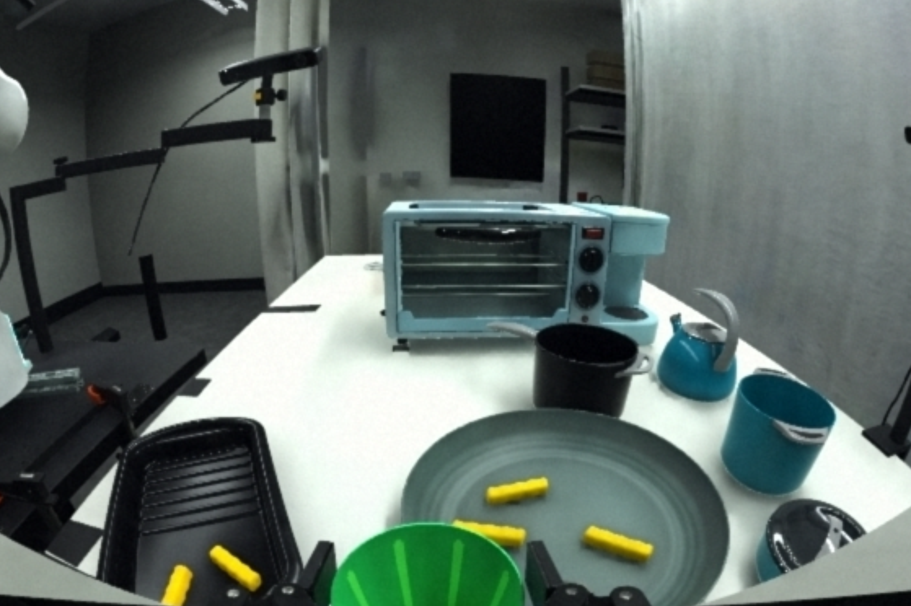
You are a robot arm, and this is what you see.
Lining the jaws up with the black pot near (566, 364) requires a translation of 5.1 in to the right and 2.5 in up.
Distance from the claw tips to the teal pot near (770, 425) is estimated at 12.1 in.
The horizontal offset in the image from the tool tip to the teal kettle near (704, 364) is 13.3 in to the right.
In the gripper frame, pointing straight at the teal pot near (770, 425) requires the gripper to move up.
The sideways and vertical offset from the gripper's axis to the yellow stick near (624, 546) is 5.4 in to the right and 2.2 in down.
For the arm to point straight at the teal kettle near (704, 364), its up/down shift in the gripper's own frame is 2.1 in up.
